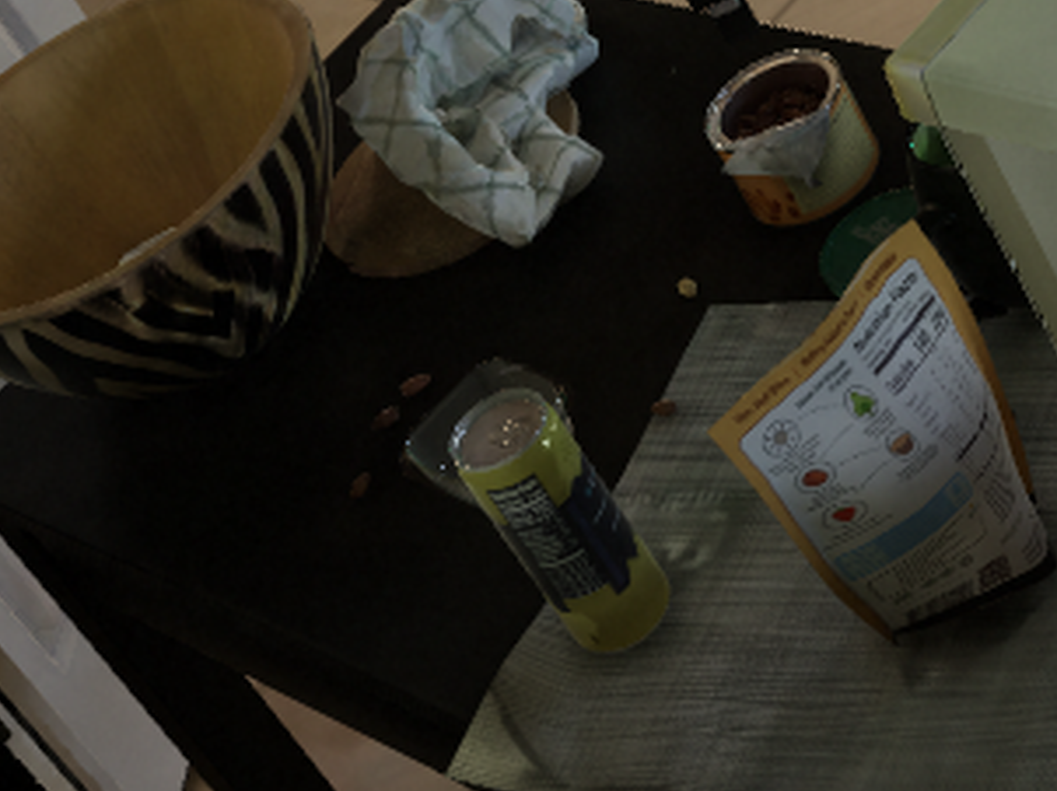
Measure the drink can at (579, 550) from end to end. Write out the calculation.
Physical size: about 14.9 cm
Endpoints: (480, 402), (640, 640)
Size in pixels = sqrt((640 - 480)^2 + (640 - 402)^2) = 287 px
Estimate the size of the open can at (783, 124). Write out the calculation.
Physical size: about 10.3 cm
Endpoints: (752, 66), (830, 213)
Size in pixels = sqrt((830 - 752)^2 + (213 - 66)^2) = 166 px
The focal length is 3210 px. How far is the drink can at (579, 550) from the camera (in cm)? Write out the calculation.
Depth = focal length * physical size / size in pixels = 3210 * 14.9 / 287 = 166.7 cm
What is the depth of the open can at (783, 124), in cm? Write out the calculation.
Depth = focal length * physical size / size in pixels = 3210 * 10.3 / 166 = 199.2 cm
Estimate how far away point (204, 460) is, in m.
1.94
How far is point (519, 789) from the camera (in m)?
1.59
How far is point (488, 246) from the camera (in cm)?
198.0
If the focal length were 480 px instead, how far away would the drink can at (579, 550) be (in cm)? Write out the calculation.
Depth = focal length * physical size / size in pixels = 480 * 14.9 / 287 = 24.9 cm
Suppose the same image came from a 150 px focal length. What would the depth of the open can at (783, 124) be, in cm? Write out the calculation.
Depth = focal length * physical size / size in pixels = 150 * 10.3 / 166 = 9.3 cm
